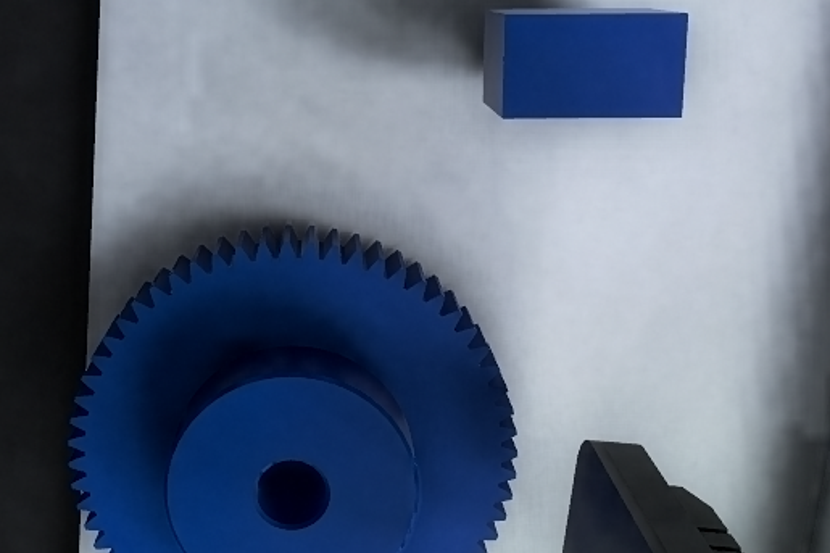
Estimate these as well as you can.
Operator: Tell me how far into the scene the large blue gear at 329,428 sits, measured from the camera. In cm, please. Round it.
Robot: 14 centimetres.
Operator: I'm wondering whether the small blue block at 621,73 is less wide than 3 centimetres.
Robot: Yep.
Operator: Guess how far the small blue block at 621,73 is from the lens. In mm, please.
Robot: 127 millimetres.
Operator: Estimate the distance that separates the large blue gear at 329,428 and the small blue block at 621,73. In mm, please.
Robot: 57 millimetres.
